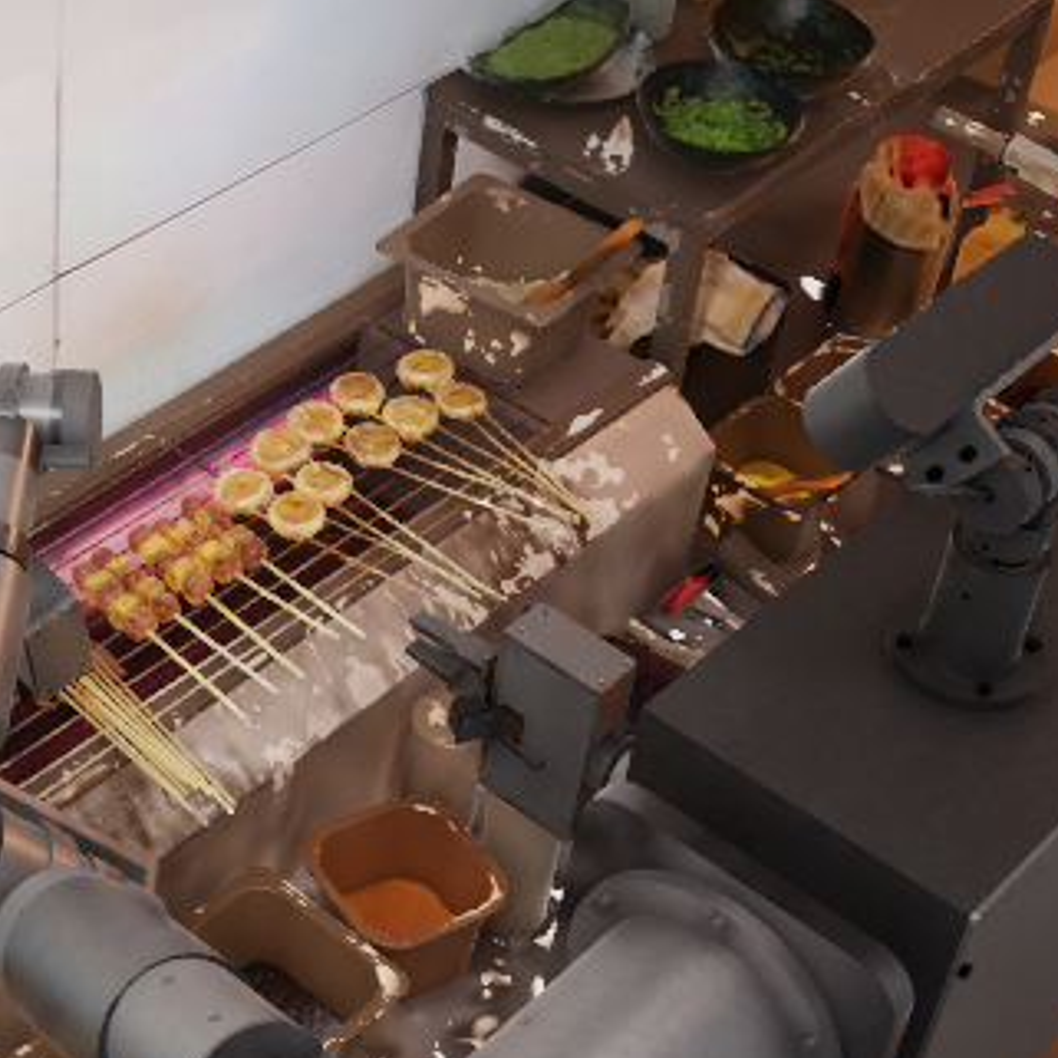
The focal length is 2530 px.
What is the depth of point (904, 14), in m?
2.382
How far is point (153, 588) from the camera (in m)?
1.879
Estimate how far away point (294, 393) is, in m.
2.171
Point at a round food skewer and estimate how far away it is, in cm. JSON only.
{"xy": [423, 416], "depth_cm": 205.0}
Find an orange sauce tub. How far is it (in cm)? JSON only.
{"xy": [397, 848], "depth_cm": 194.4}
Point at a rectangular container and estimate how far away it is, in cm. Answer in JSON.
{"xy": [459, 255], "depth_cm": 222.1}
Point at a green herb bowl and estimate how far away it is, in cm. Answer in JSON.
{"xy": [664, 87], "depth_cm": 219.9}
